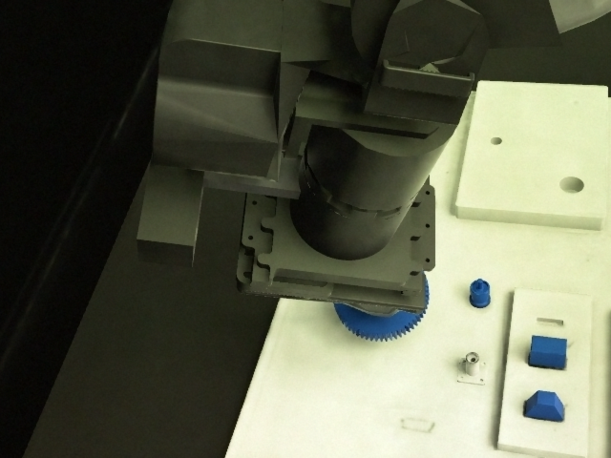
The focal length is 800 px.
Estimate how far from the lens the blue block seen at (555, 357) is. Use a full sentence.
The blue block seen at (555, 357) lies at roughly 47.8 centimetres from the camera.
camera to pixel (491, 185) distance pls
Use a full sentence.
Relative to the camera, pixel (491, 185) sits at a depth of 59.2 centimetres.
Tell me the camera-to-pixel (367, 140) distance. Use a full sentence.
Pixel (367, 140) is at a depth of 30.9 centimetres.
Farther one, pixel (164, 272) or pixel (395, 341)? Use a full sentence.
Seen from the camera, of pixel (164, 272) and pixel (395, 341) the further one is pixel (164, 272).
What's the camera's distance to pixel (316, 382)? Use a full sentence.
In this image, the depth of pixel (316, 382) is roughly 51.6 centimetres.
